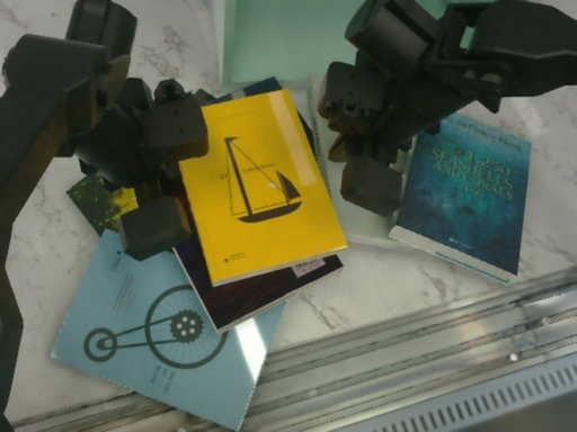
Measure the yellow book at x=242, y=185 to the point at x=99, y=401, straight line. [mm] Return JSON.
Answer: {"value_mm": 281}
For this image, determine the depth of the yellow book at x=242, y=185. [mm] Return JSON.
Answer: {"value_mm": 771}
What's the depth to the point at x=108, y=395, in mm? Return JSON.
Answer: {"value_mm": 743}
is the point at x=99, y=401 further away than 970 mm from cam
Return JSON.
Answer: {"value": false}
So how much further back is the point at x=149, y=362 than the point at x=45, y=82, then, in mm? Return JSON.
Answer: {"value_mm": 260}
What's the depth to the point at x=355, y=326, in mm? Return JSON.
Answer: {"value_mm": 807}
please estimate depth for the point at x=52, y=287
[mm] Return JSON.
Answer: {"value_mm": 788}
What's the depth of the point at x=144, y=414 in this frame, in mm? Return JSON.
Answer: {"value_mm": 745}
